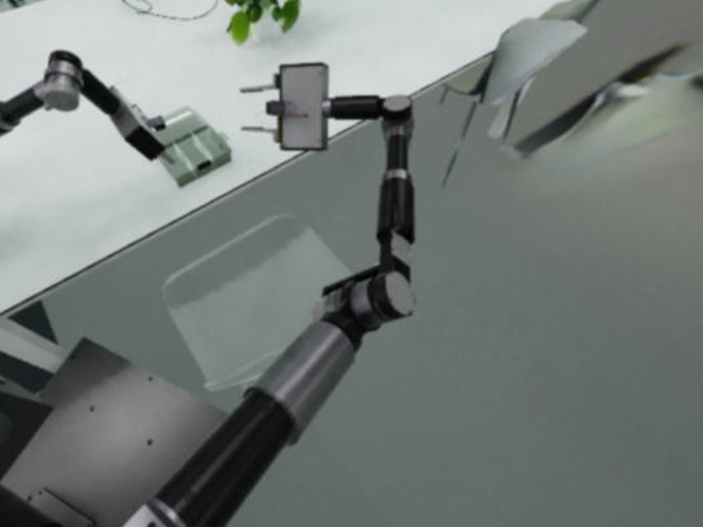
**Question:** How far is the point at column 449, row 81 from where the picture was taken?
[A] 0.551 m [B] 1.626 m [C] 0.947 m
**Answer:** [B] 1.626 m

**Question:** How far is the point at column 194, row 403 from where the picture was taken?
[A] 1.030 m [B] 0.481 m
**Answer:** [A] 1.030 m

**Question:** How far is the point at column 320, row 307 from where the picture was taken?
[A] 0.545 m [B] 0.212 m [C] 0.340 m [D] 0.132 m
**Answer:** [A] 0.545 m

